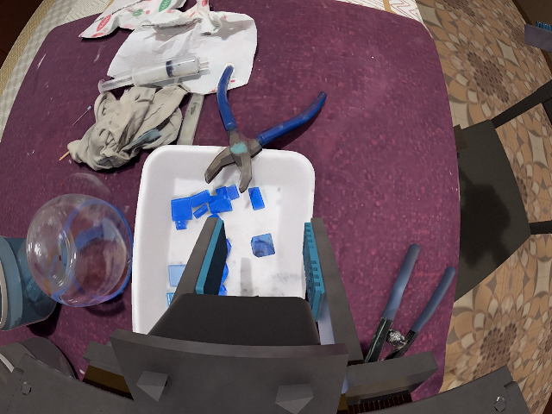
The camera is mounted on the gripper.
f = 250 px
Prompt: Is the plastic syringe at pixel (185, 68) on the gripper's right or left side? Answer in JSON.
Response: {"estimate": "left"}

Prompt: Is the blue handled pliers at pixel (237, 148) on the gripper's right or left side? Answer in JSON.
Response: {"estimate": "left"}

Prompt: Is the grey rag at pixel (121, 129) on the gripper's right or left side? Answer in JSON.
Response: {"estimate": "left"}

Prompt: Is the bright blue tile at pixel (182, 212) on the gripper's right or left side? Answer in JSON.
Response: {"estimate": "left"}

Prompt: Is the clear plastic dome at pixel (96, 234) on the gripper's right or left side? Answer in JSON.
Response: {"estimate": "left"}

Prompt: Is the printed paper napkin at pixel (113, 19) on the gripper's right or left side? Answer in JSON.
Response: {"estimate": "left"}

